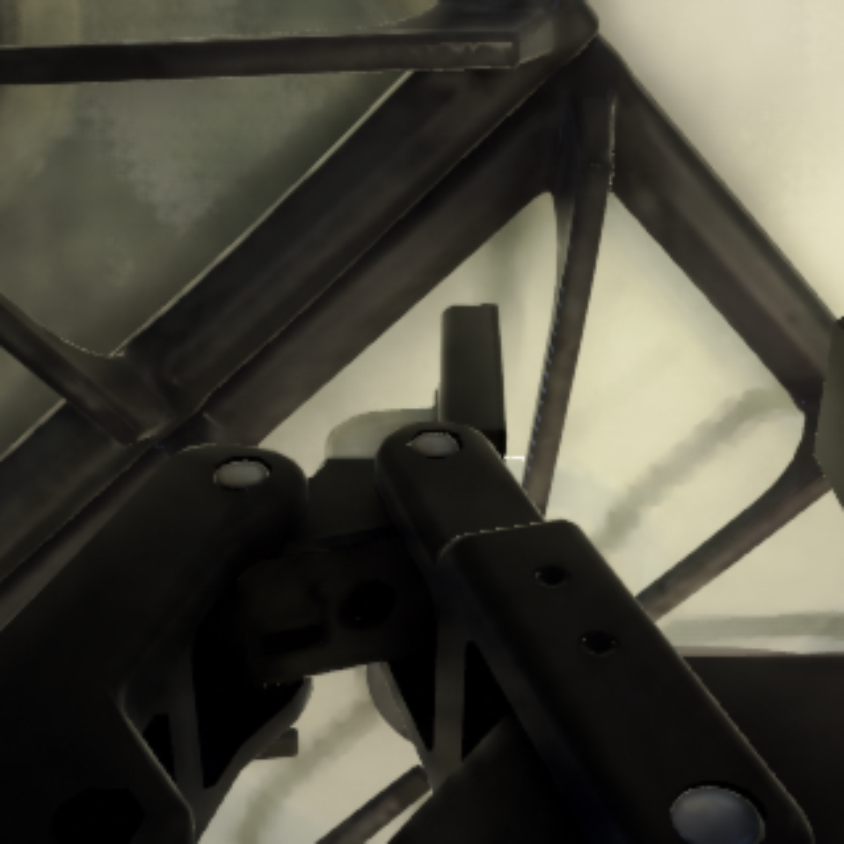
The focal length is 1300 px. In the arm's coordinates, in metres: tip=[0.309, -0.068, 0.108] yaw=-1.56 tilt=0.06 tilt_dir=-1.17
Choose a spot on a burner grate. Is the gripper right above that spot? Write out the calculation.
Burner grate: at (120, 402)
Where the gripper would land: (547, 141)
Offset right in the image ~ -0.093 m
Offset up in the image ~ -0.053 m
Image right, in the arm's axes = (cos(yaw), sin(yaw)) = (cos(-1.56), sin(-1.56)) = (0.011, -1.000)
Image up, in the arm's axes = (-sin(yaw), cos(yaw)) = (1.000, 0.011)
Move = offset right * image right + offset up * image up = -0.093 * (0.011, -1.000) + (-0.053) * (1.000, 0.011) = (-0.054, 0.092) m
Goal = tip + move = (0.309, -0.068) + (-0.054, 0.092) = (0.255, 0.024) m
Distance to move = sqrt((-0.054)**2 + 0.092**2) = 0.107 m
Lined up (within 0.02 m)? 0.107 >= 0.02, so no
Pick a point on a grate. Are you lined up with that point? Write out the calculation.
Grate: at (755, 291)
Where the gripper would land: (547, 141)
Offset right in the image ~ 0.052 m
Offset up in the image ~ -0.036 m
Image right, in the arm's axes = (cos(yaw), sin(yaw)) = (cos(-1.56), sin(-1.56)) = (0.011, -1.000)
Image up, in the arm's axes = (-sin(yaw), cos(yaw)) = (1.000, 0.011)
Move = offset right * image right + offset up * image up = 0.052 * (0.011, -1.000) + (-0.036) * (1.000, 0.011) = (-0.035, -0.052) m
Goal = tip + move = (0.309, -0.068) + (-0.035, -0.052) = (0.274, -0.120) m
Distance to move = sqrt((-0.035)**2 + (-0.052)**2) = 0.063 m
Lined up (within 0.02 m)? 0.063 >= 0.02, so no
